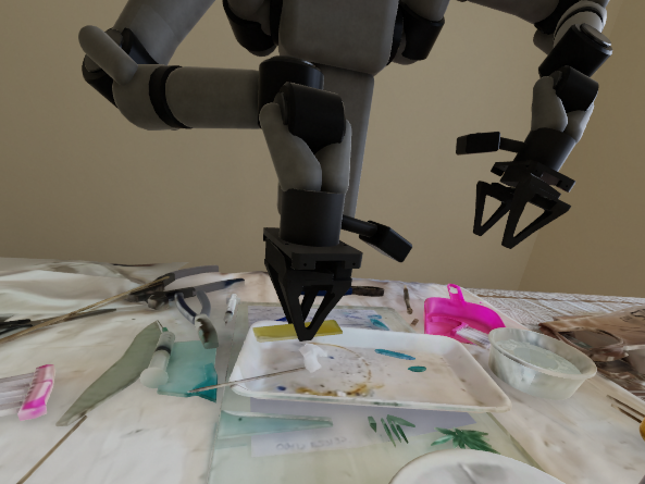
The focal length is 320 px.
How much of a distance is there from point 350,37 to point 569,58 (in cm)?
33.0

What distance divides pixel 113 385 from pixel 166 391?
49 millimetres

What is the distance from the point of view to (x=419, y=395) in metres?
0.30

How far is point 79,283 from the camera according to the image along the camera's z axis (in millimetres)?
481

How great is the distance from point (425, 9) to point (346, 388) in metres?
0.66

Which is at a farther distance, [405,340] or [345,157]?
[405,340]

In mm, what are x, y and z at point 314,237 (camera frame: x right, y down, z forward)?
(-6, 3, 284)

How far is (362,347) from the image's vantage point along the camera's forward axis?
1.285 ft

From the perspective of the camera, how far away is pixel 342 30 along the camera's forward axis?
623 mm

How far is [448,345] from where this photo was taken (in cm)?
40.5

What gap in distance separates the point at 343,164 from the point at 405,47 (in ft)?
1.64

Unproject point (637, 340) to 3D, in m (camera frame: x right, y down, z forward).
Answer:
(0.454, 0.148, 0.429)

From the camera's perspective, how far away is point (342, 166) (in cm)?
29.6

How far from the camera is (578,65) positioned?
0.47m

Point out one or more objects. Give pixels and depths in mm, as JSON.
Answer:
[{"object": "pliers", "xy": [201, 319], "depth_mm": 402}]

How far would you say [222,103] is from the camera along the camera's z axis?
0.38m

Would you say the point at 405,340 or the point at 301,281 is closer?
the point at 301,281
